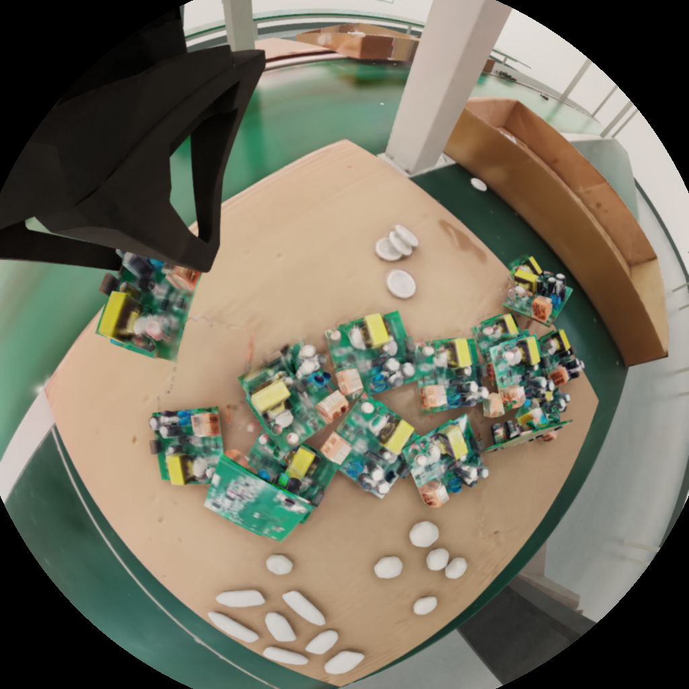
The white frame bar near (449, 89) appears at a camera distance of 0.110 m.
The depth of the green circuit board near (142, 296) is 0.085 m.
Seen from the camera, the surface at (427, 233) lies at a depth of 0.183 m.
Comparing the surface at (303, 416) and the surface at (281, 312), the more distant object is the surface at (281, 312).
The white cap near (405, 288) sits 0.166 m from the camera.
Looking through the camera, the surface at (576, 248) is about 0.178 m away.
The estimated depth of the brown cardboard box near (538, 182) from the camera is 0.163 m.
